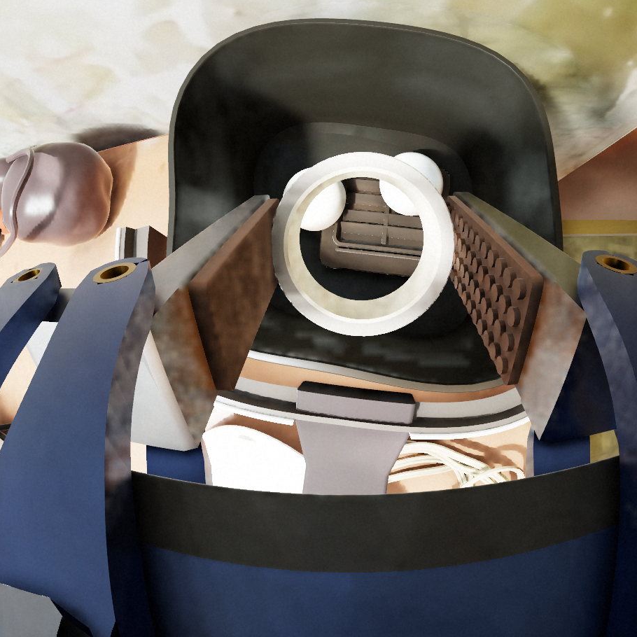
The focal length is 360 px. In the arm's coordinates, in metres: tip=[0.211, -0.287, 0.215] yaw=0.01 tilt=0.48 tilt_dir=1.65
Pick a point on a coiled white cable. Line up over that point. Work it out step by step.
Coiled white cable: pixel (483, 471)
Going straight down, the gripper lands at: (367, 263)
Gap right in the picture ≈ 0.075 m
Gap up in the picture ≈ -0.139 m
Picture right, in the arm's axes = (cos(yaw), sin(yaw)) = (cos(0.01), sin(0.01)) = (1.000, 0.010)
Picture up, in the arm's axes = (-sin(yaw), cos(yaw)) = (-0.010, 1.000)
Move = gap right × picture right + gap up × picture up = 0.075 × (1.000, 0.010) + (-0.139) × (-0.010, 1.000) = (0.076, -0.138) m
Target = tip + move = (0.211, -0.287) + (0.076, -0.138) = (0.287, -0.425) m
Distance to move = √(0.076² + (-0.138)²) = 0.158 m
Lined up before moving (within 0.02 m)? 0.158 ≥ 0.02, so no
